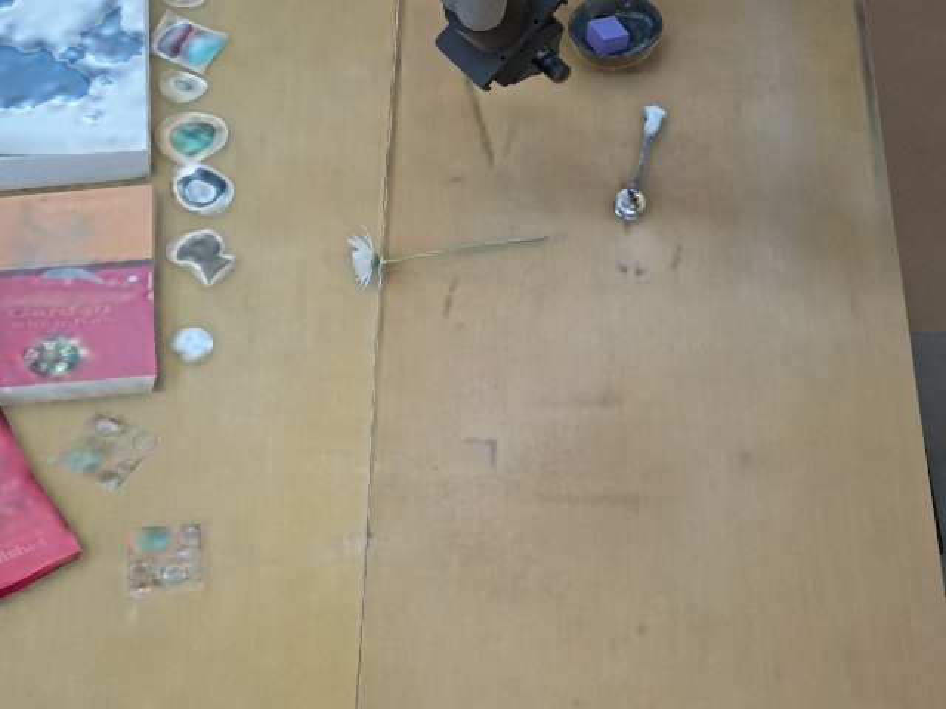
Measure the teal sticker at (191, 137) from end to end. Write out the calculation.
Real size ≈ 6.6 cm
Opposite edges: (155, 137), (227, 137)
Size in pixels = 227 - 155 = 72 px
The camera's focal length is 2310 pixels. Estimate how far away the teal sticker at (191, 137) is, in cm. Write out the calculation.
Distance from the camera = focal length * real size / size in pixels = 2310 * 6.6 / 72 = 211.8 cm
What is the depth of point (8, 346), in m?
1.935
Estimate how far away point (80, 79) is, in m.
2.124
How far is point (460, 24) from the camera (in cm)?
186.5
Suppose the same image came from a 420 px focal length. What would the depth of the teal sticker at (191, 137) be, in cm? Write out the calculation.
Distance from the camera = focal length * real size / size in pixels = 420 * 6.6 / 72 = 38.5 cm
